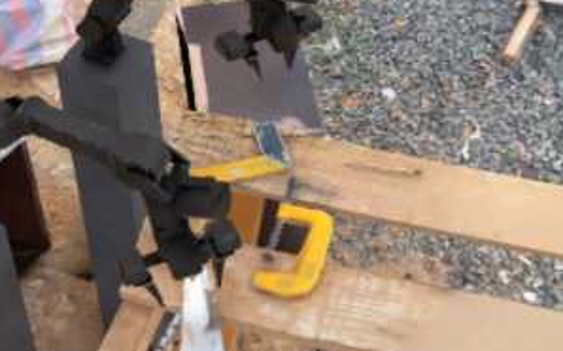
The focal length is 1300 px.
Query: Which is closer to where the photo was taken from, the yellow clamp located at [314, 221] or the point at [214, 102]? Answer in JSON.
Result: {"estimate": "yellow clamp located at [314, 221]"}
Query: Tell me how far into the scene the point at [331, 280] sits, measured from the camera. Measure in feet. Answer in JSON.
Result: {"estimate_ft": 7.1}
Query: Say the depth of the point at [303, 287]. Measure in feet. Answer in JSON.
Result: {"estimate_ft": 7.0}
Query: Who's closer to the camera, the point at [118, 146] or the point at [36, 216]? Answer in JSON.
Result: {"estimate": "point at [118, 146]"}
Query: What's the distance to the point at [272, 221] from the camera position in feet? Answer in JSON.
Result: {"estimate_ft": 10.1}
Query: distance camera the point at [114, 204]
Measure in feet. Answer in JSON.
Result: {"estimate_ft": 9.1}
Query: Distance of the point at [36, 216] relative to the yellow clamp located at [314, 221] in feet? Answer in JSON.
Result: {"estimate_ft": 3.8}
